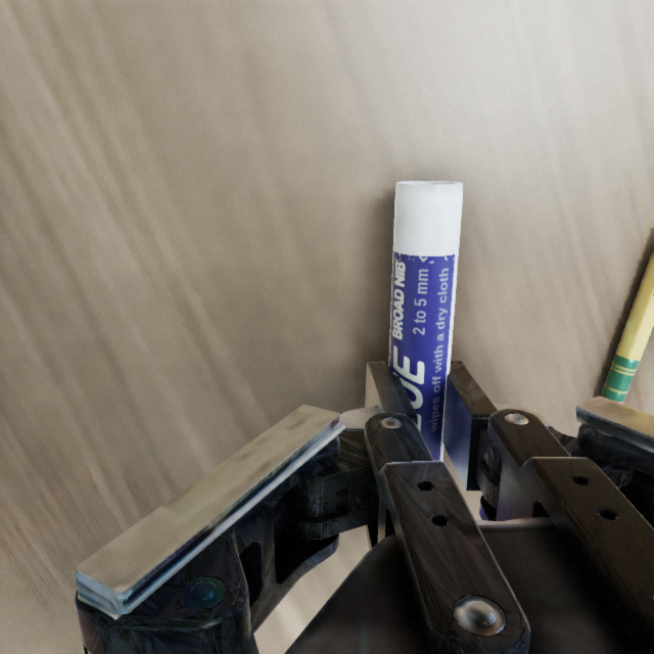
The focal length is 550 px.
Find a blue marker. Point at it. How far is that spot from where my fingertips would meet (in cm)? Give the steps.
Where the fingertips would meet: at (412, 391), depth: about 16.8 cm
Blue marker: at (414, 241), depth: about 13.9 cm
Ahead = object depth - fingertip depth = 13.9 - 16.8 = -2.9 cm
Right of the fingertips: about -0.4 cm
Down from the fingertips: about -4.1 cm
Straight-line distance = sqrt(ahead^2 + right^2 + down^2) = sqrt((-2.9)^2 + (-0.4)^2 + (-4.1)^2) = 5.0 cm
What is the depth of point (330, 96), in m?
0.149
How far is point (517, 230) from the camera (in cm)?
16.3
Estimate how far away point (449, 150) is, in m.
0.155
